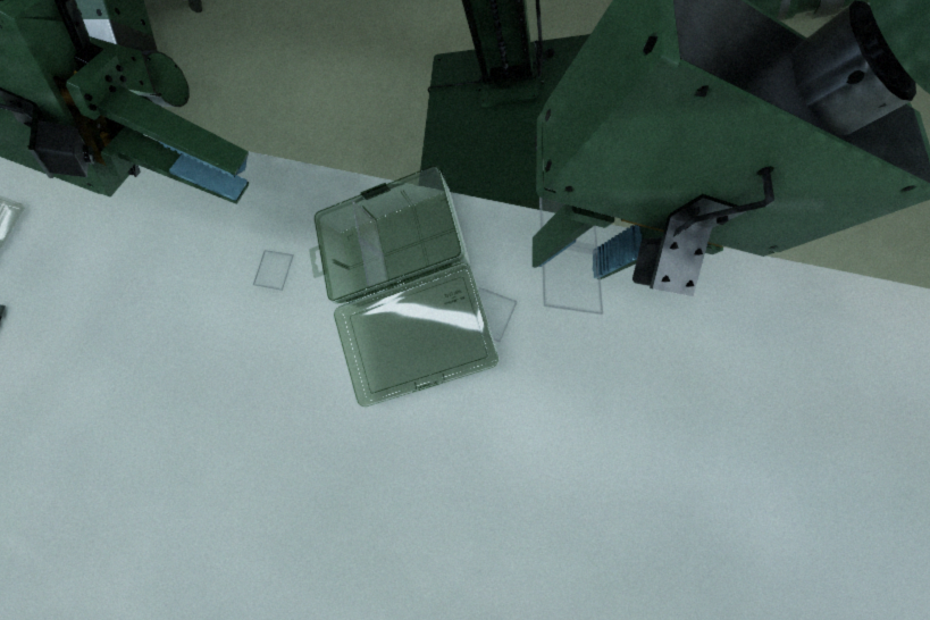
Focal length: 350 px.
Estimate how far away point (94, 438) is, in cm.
48.8
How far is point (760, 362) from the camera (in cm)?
34.1
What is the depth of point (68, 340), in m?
0.53
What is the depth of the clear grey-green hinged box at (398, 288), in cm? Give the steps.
Actual span ≈ 24.1 cm
Endpoints: (367, 189), (430, 387)
Apparent span = √((430 - 367)² + (387 - 189)²) = 208 px
Distance = focal length × actual span / apparent span = 350 × 24.1 / 208 = 40.6 cm
